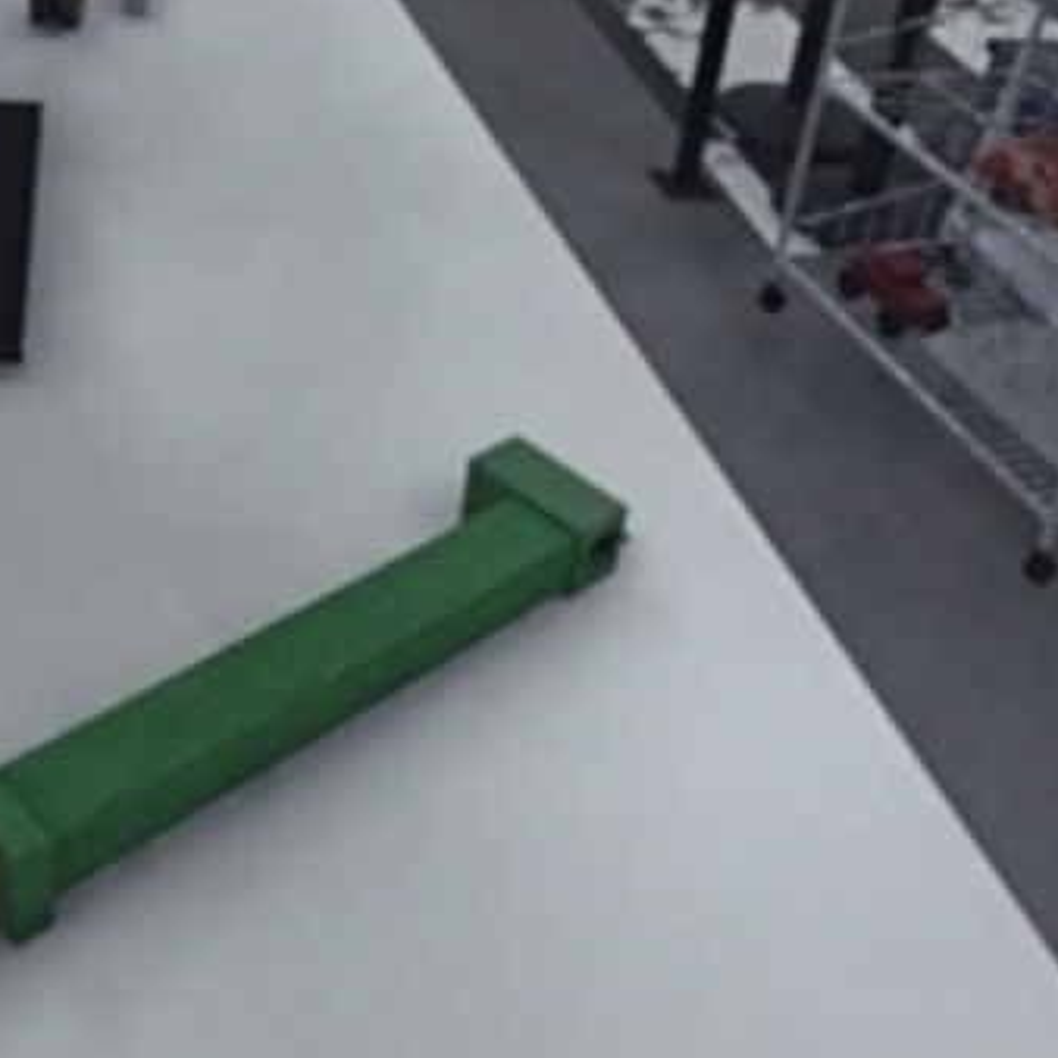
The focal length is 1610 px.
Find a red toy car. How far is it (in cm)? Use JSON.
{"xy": [893, 280], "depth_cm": 213.1}
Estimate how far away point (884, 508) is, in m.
2.037
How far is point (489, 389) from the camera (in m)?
0.667
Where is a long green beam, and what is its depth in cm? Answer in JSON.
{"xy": [136, 777], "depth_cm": 43.3}
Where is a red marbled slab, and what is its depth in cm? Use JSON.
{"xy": [1053, 189], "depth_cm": 183.2}
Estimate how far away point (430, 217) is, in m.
0.784
